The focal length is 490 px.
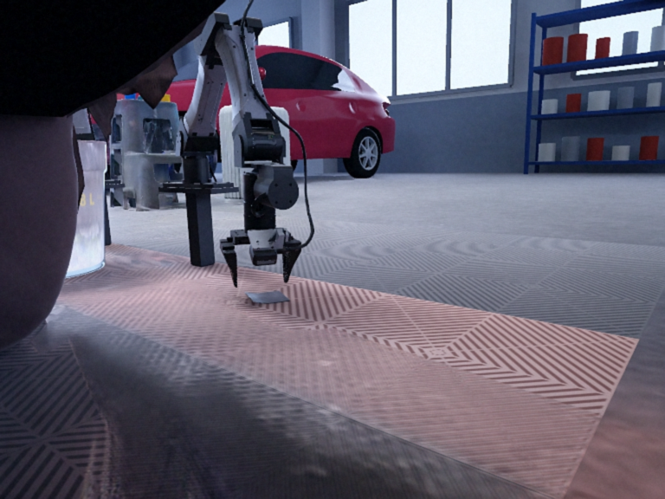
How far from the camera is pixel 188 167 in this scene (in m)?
1.14

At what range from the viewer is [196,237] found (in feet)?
3.86

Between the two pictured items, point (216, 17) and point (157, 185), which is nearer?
point (216, 17)

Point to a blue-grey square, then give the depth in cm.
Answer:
[269, 300], 89.0 cm

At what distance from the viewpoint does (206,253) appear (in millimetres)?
1192

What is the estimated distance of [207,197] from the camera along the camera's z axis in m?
1.18

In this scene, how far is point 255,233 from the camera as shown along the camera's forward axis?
83.5cm

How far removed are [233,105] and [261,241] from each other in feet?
0.83

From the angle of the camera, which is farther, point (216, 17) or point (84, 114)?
point (84, 114)

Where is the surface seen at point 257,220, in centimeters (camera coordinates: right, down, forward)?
(-13.2, -5.1, 85.9)

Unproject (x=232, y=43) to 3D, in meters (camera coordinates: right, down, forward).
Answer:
(-0.175, -0.360, 0.852)

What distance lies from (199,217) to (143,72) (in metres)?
0.81

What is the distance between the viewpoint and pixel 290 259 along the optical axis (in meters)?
0.90

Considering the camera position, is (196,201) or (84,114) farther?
(84,114)

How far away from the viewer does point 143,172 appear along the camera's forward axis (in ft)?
8.42

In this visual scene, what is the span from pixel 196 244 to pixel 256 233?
0.40m

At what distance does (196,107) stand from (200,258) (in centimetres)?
35.5

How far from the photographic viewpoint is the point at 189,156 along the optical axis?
3.748ft
